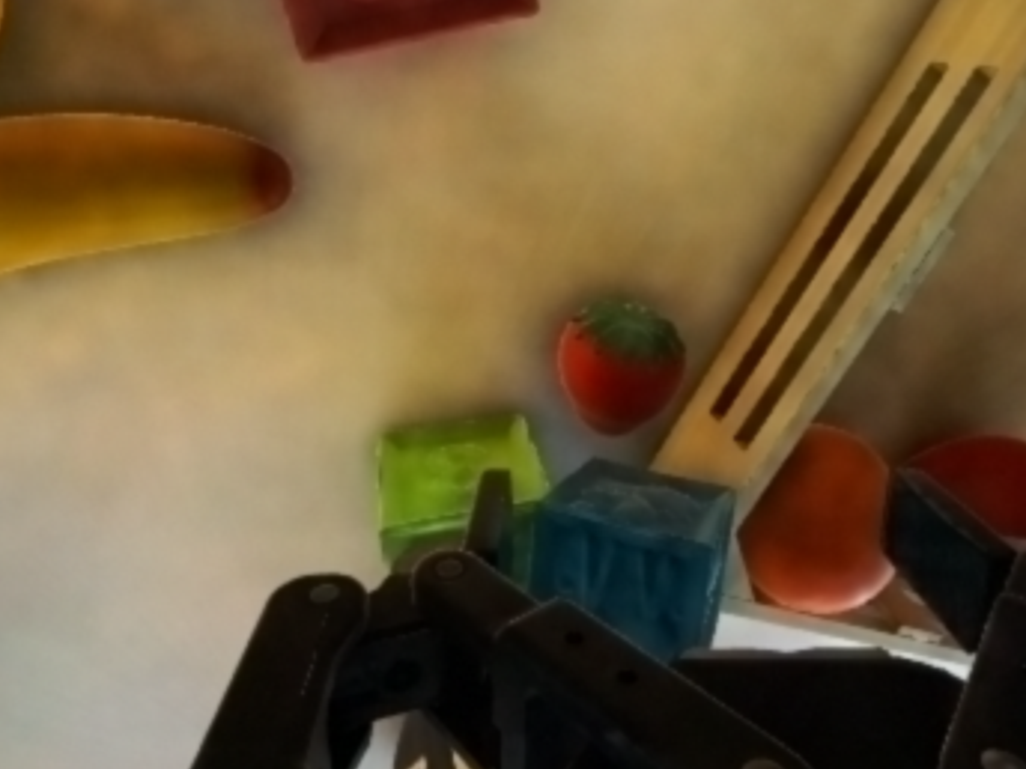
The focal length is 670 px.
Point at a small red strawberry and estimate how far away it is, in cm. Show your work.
Position in the image: (633, 377)
Edge pixels: (593, 304), (651, 420)
Span in pixels = sqrt((651 - 593)^2 + (420 - 304)^2) = 130 px
Real span ≈ 4.5 cm
Depth = focal length * real span / span in pixels = 670 * 4.5 / 130 = 23.2 cm
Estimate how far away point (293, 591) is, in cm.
10.1
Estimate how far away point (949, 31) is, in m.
0.226
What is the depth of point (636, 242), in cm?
24.5
